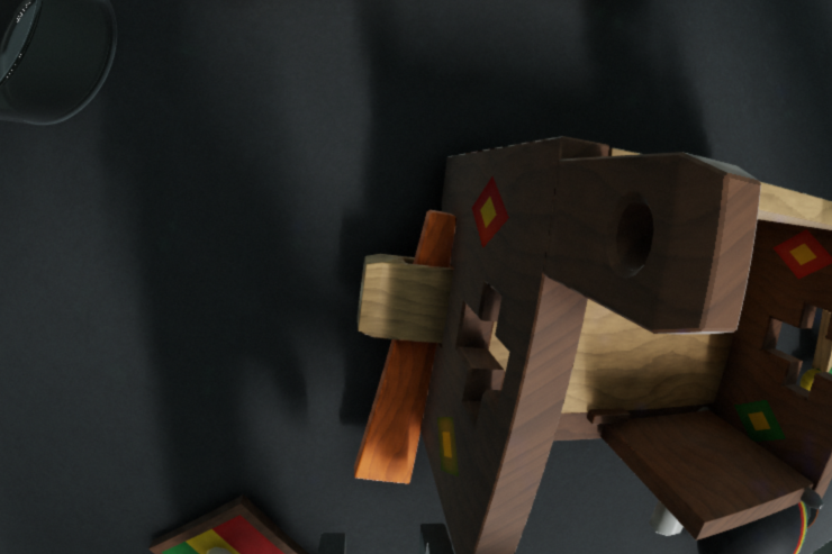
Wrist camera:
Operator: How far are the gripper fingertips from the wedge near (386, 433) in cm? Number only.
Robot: 4.1
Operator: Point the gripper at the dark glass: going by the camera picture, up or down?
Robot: up
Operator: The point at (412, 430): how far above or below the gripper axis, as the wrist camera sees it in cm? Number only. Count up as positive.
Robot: 2.6
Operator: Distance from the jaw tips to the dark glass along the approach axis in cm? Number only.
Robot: 4.4
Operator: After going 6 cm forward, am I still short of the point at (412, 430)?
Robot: No
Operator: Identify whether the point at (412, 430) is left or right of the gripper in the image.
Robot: right
